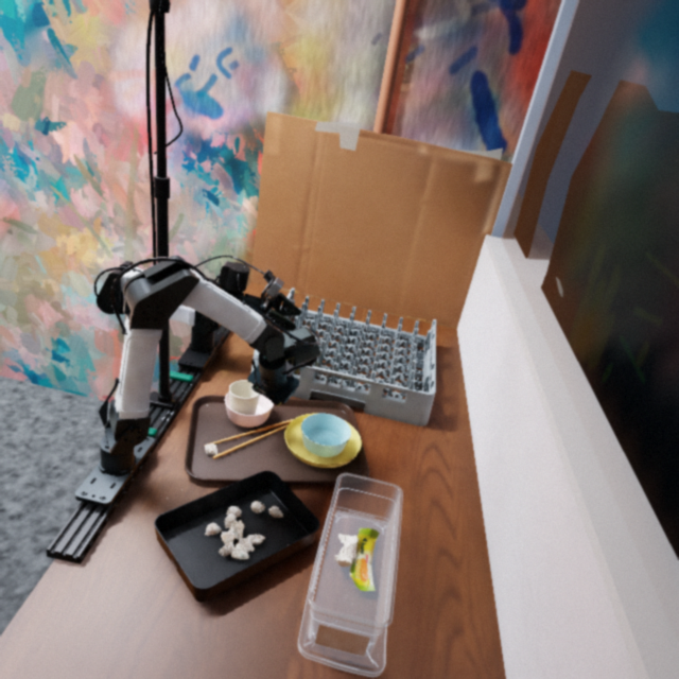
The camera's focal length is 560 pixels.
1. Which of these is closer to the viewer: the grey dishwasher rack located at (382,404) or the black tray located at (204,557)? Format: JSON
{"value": "black tray"}
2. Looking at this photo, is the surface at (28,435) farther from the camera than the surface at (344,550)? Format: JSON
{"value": true}
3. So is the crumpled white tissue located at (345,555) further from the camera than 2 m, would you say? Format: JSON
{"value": false}
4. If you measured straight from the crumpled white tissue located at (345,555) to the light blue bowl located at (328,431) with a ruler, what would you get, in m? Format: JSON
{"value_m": 0.38}
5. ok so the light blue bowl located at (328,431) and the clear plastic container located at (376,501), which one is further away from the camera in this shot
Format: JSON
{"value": "light blue bowl"}
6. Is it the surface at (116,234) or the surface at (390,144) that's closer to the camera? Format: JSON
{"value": "surface at (390,144)"}
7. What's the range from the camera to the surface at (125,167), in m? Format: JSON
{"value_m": 2.01}
